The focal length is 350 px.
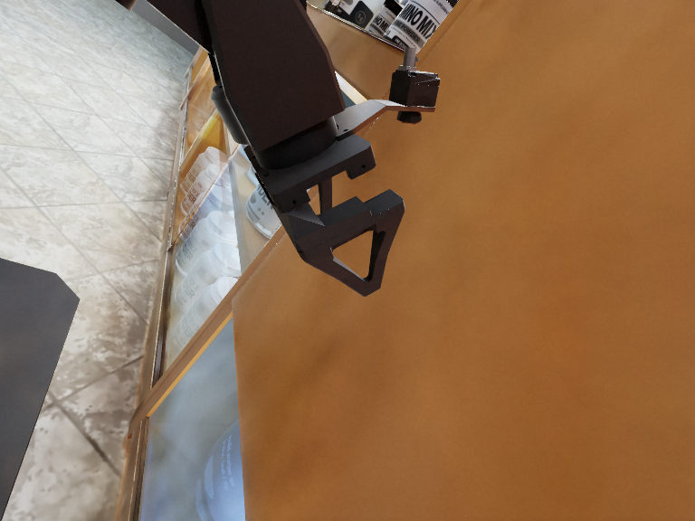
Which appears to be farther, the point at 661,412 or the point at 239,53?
the point at 661,412

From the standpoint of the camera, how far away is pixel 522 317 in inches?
10.69

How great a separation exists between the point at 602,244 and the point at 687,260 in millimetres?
46

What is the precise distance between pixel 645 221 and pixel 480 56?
28.2 centimetres

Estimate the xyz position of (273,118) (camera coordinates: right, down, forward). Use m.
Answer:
(-0.038, -0.074, 0.182)

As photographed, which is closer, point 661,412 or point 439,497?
point 661,412

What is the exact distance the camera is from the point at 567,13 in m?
0.344

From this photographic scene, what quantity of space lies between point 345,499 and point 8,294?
0.824 m

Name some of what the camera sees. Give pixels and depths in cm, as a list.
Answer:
- glass door [202, 159]: 144.7 cm

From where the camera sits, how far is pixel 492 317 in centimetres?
28.9

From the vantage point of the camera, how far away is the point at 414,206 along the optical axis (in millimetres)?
403

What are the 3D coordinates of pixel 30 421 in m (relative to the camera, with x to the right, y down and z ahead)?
(-0.548, 0.279, 0.604)

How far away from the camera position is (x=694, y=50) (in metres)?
0.251

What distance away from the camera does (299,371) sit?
1.467 feet

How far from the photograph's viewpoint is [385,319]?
37.3 centimetres

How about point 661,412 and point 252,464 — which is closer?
point 661,412

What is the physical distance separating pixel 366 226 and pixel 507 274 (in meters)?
0.159

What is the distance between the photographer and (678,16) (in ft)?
0.878
